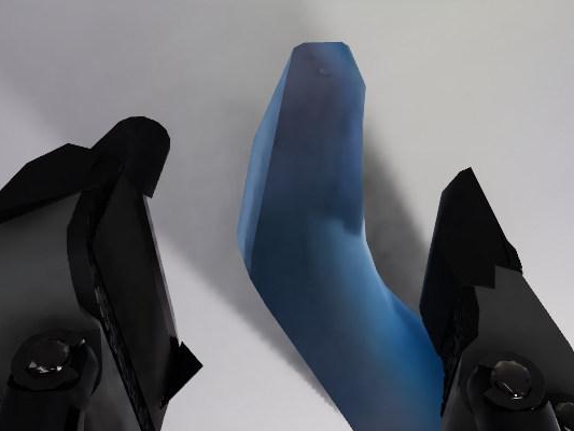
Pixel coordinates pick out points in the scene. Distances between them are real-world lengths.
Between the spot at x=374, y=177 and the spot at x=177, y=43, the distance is 0.082 meters.
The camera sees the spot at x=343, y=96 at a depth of 0.104 meters.
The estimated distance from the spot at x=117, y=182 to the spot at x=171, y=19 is 0.141 meters.
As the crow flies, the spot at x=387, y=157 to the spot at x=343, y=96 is 0.116 meters.
